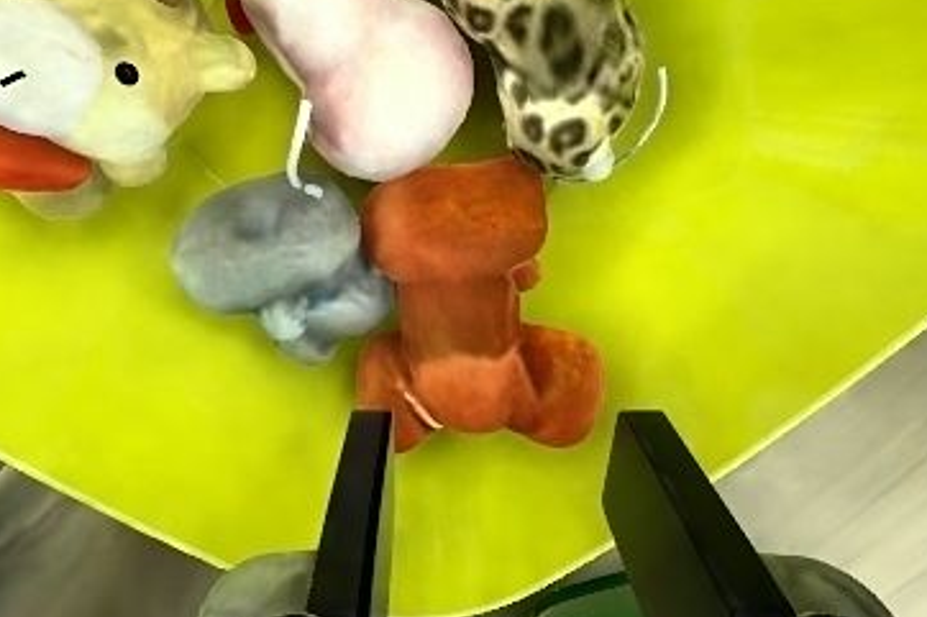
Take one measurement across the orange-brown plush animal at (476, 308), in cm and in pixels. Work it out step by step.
Real span ≈ 6.6 cm
Opposite edges: (470, 163), (482, 435)
Span in pixels = sqrt((482 - 470)^2 + (435 - 163)^2) = 272 px
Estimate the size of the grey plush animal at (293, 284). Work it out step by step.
Real span ≈ 5.0 cm
Opposite edges: (224, 189), (337, 345)
Span in pixels = sqrt((337 - 224)^2 + (345 - 189)^2) = 193 px
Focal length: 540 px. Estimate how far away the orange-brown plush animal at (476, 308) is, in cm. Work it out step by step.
Distance from the camera = focal length * real span / span in pixels = 540 * 6.6 / 272 = 13.1 cm
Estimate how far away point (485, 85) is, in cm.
15.3
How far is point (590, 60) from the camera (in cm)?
11.2
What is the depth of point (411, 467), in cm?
16.4
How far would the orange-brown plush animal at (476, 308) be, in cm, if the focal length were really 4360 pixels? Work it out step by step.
Distance from the camera = focal length * real span / span in pixels = 4360 * 6.6 / 272 = 105.8 cm
